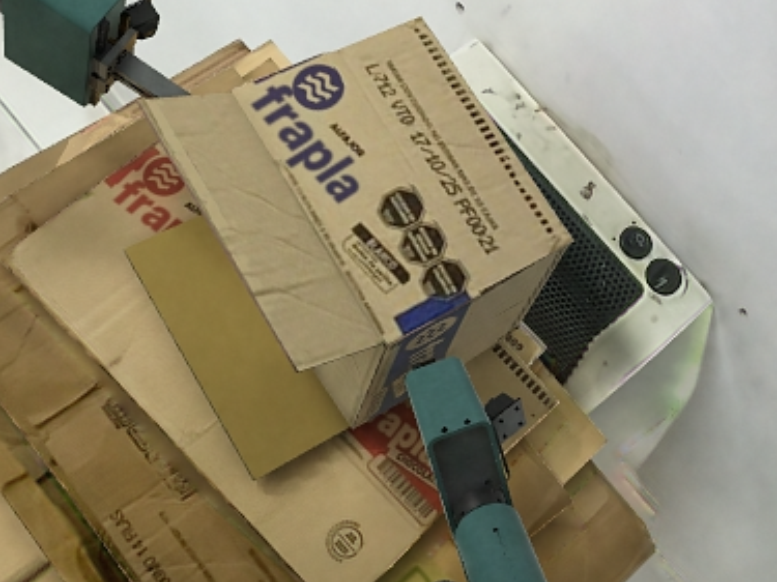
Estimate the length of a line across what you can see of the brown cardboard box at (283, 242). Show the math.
Actual size ≈ 32.8 cm
Edge pixels: (159, 313), (495, 123)
Size in the image = √((495 - 159)² + (313 - 123)²) = 386 px
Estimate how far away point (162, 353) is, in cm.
110.1
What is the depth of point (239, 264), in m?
0.881
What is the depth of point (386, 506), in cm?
108.1
